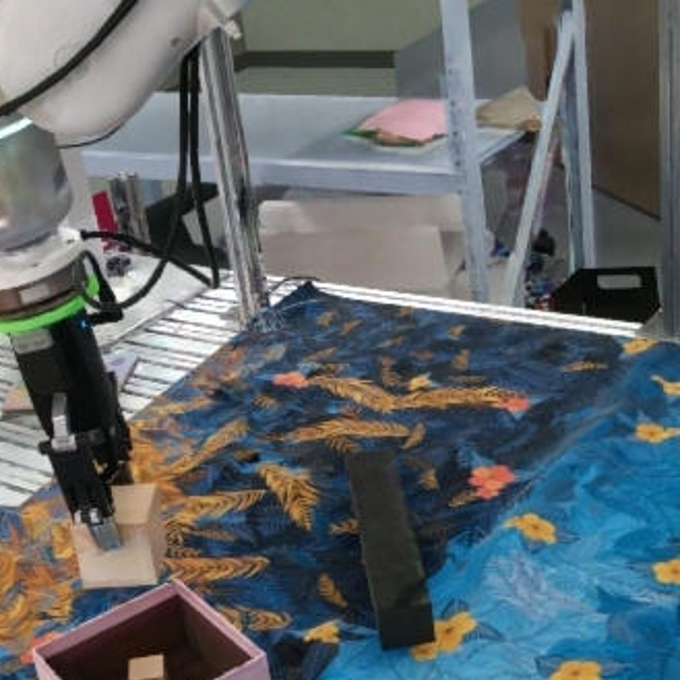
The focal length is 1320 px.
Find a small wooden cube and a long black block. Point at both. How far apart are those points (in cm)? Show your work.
Small wooden cube: pixel (147, 674), depth ~ 112.2 cm
Long black block: pixel (389, 509), depth ~ 126.7 cm
Offset across the image ~ 26.2 cm
Depth offset = 126.7 - 112.2 = 14.5 cm
Total distance = sqrt(offset across the image**2 + depth offset**2) = sqrt(26.2**2 + 14.5**2) = 29.9 cm
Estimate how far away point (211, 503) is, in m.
1.42
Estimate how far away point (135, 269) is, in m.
2.06
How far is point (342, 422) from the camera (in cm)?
152.0
